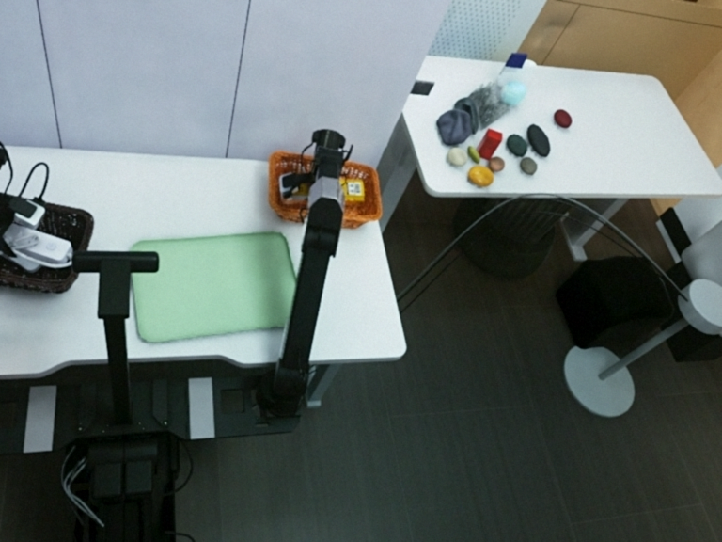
Compute the norm of the vector from the pale turquoise blob near 510,91 to the dark grey cloth near 459,121. Answer: The distance is about 0.9ft.
Compute the norm of the vector from the red box near 488,151 to the spot at pixel 461,27. Answer: The distance is about 2.0ft.
Compute the norm of the vector from the spot at pixel 33,62 to the spot at pixel 627,146. Answer: The distance is about 6.1ft.
Compute the norm of the vector from the spot at pixel 374,329 to the spot at pixel 215,263. Answer: The distance is about 1.4ft.
Compute the norm of the vector from the spot at pixel 467,79 to the spot at pixel 684,290. Answer: The distance is about 3.3ft.
